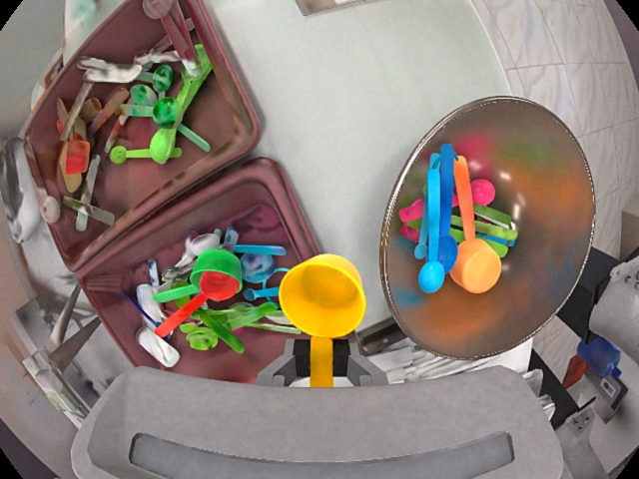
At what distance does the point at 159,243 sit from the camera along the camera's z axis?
0.278 m

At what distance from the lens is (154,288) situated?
32.3 cm

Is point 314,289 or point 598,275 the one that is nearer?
point 314,289

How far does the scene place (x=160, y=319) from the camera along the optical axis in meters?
0.332

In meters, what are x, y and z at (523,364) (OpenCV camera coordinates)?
(0.391, 0.240, 0.355)

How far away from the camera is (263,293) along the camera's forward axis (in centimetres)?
30.2

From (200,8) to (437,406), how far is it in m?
0.313

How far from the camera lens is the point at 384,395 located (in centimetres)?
9.3

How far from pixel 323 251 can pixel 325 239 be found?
1.6cm

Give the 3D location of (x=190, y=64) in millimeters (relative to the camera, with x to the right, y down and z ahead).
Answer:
(-120, -163, 186)

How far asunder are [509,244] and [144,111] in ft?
1.515

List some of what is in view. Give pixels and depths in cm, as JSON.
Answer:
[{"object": "yellow measuring cup", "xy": [330, 282], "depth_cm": 15.2}, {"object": "green measuring spoon", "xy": [173, 112], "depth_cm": 22.1}, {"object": "red measuring cup", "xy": [219, 285], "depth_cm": 28.7}, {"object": "maroon utensil basket", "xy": [187, 58], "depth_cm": 18.4}]

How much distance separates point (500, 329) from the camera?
0.217 m

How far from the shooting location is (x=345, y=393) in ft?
0.315

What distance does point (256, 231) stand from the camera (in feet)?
0.980

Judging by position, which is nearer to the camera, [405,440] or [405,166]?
[405,440]

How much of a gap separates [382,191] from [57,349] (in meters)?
1.680

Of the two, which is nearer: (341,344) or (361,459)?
(361,459)
